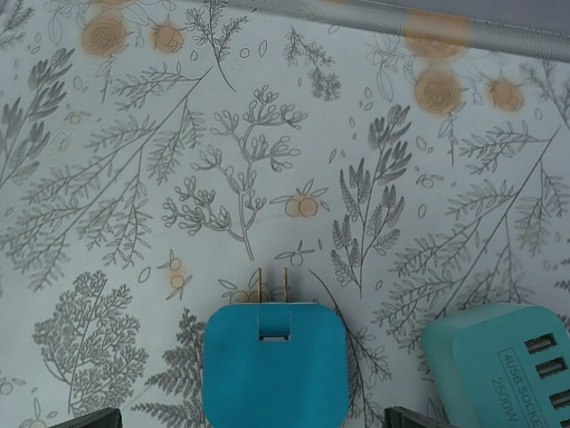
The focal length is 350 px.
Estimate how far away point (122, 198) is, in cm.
19.3
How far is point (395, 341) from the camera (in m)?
0.18
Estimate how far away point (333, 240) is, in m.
0.19
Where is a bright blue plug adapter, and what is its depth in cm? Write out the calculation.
Pixel: (237, 378)
Edge pixels: (203, 351), (346, 351)
Span in the image = 346 - 203 = 143 px
Real span ≈ 6.5 cm
Depth = focal length · real span / span in the image = 350 · 6.5 / 143 = 15.9 cm
